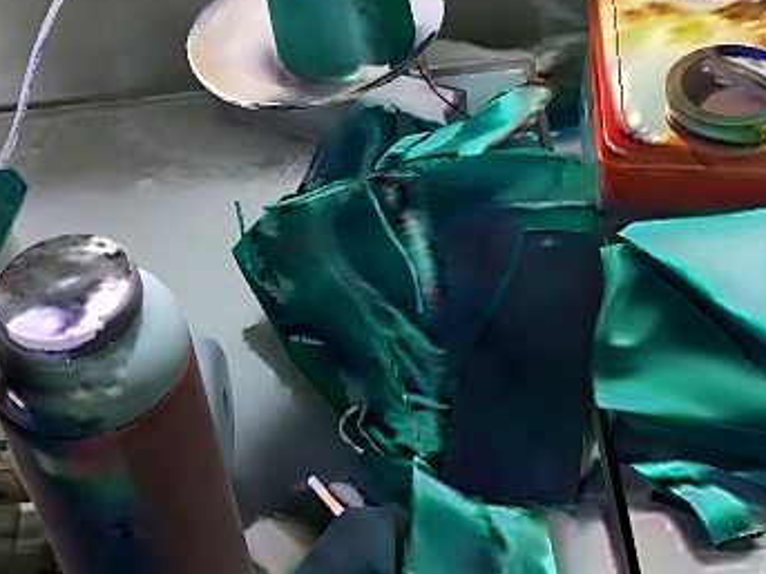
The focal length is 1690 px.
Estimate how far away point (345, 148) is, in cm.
107.3
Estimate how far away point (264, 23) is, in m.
0.827
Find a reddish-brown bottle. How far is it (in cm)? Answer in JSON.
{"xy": [92, 456], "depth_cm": 67.3}
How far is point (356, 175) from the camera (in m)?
1.050
